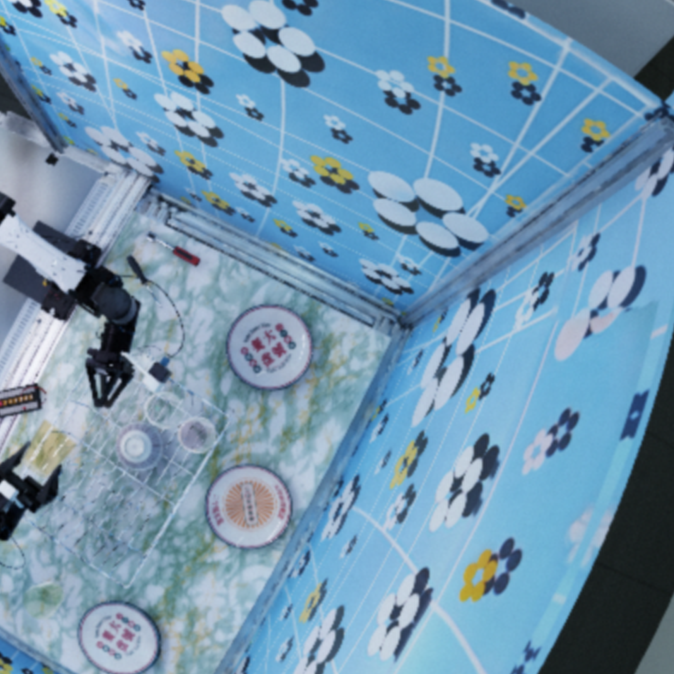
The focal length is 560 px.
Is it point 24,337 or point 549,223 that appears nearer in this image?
point 549,223

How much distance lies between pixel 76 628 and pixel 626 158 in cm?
140.2

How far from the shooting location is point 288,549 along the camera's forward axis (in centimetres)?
123.0

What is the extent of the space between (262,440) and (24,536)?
2.065 ft

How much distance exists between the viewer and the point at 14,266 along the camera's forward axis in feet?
3.975

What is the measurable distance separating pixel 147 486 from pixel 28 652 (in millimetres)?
595

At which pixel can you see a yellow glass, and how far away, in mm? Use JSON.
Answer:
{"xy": [50, 455], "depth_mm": 898}

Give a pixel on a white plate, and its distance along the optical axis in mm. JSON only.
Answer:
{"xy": [255, 337], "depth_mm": 1264}

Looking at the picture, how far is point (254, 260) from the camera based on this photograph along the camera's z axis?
4.344 feet

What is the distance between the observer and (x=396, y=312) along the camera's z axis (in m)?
1.374

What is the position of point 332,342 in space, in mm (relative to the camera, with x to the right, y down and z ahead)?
(-10, 14, 1300)

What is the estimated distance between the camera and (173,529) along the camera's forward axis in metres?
1.186

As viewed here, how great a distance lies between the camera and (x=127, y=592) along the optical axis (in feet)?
3.759

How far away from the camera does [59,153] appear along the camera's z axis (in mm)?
1292

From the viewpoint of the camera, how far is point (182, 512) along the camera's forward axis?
3.919 feet

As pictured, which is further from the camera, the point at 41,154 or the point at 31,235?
the point at 41,154

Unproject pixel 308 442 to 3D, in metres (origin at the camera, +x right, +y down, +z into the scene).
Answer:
(-0.062, 0.239, 1.257)

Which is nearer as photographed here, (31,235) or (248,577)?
(31,235)

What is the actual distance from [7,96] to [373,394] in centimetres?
212.5
